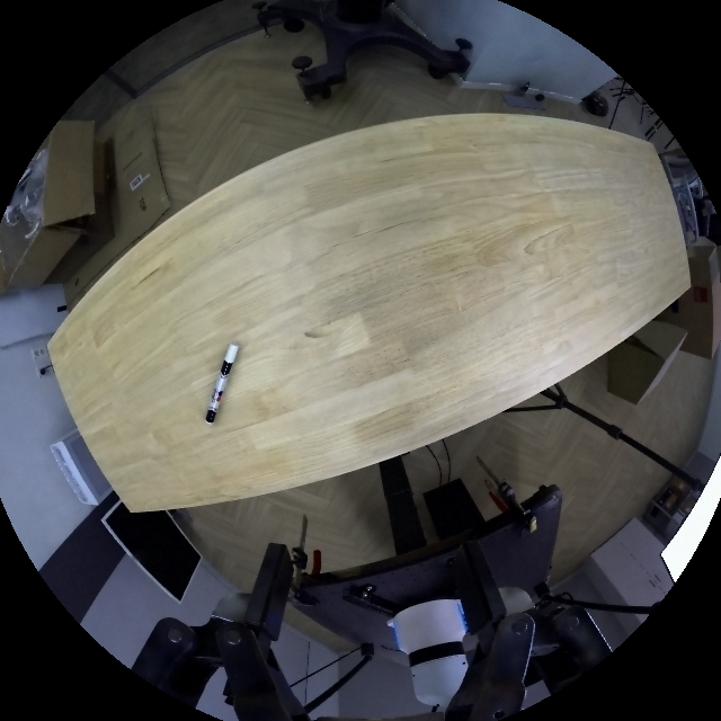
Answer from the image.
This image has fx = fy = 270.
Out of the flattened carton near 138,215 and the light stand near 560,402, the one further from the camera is the flattened carton.
